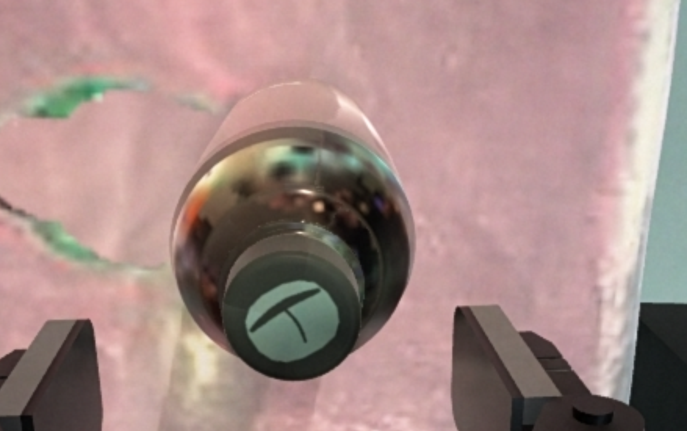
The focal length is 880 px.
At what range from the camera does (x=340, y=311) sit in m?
0.179

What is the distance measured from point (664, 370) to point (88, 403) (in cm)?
72.0

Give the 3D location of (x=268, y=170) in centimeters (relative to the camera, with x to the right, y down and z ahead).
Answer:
(-1.7, -1.0, 20.2)

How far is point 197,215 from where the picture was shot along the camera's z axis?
0.673ft

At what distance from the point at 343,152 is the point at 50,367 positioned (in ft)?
0.338

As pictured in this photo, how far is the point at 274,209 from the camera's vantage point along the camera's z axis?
19.6 cm

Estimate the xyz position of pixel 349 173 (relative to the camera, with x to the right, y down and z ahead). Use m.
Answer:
(0.001, -0.010, 0.206)

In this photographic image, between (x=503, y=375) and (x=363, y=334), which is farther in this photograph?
(x=363, y=334)

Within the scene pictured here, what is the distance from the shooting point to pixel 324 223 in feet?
0.646

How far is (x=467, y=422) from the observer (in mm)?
142

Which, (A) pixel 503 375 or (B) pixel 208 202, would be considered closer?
(A) pixel 503 375

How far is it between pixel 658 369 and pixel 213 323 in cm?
66.9

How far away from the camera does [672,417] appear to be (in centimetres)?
75.7

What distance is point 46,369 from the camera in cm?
12.4

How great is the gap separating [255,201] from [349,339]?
39 mm

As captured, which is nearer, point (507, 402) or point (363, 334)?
point (507, 402)

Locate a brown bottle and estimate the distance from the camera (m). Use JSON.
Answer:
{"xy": [332, 187], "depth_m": 0.201}

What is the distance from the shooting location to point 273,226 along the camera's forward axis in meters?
0.189
